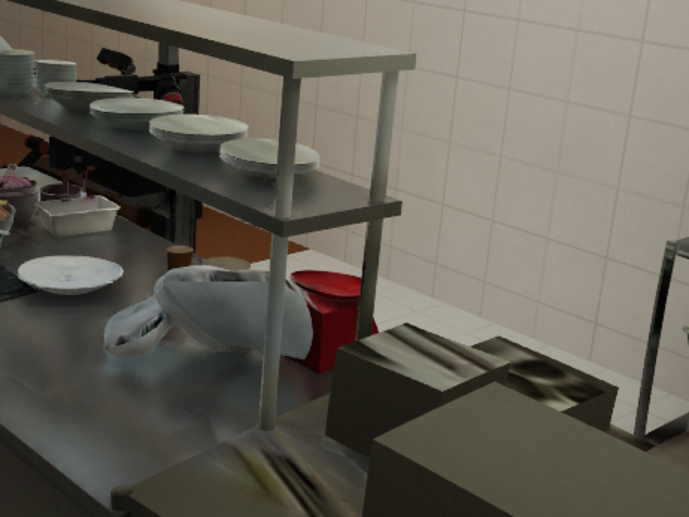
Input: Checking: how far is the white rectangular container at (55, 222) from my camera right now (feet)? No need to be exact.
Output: It's about 10 ft away.
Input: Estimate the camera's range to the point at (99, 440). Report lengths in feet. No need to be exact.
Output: The point at (99, 440) sits about 7 ft away.
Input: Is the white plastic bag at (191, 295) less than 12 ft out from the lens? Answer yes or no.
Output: yes
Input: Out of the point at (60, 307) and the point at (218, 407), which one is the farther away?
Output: Looks like the point at (60, 307).
